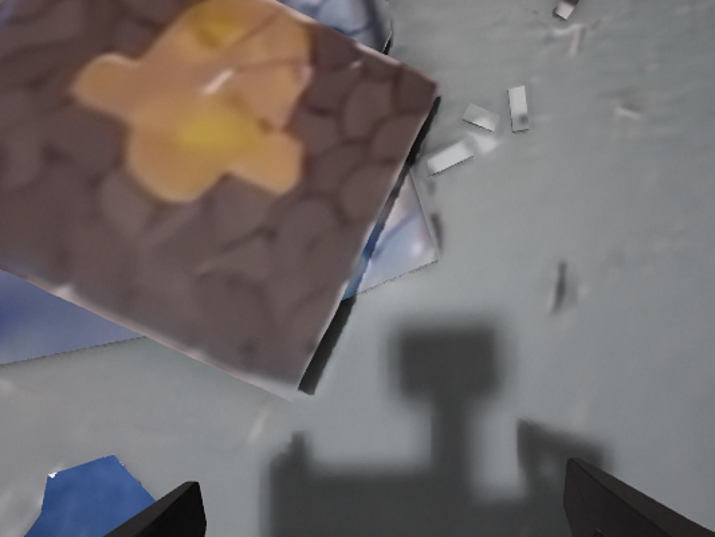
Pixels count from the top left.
| point column 639, row 165 to the small white rectangular scrap at pixel column 518, row 105 straight line | 5.6 centimeters |
| dist point column 662, row 133 to point column 389, row 239 | 12.3 centimeters |
| camera-to-small white rectangular scrap at pixel column 518, row 105 distance | 18.5 centimeters |
| point column 246, row 14 z-depth | 17.8 centimeters |
| range to point column 639, row 165 | 18.1 centimeters |
| estimated depth of point column 401, row 266 | 18.4 centimeters |
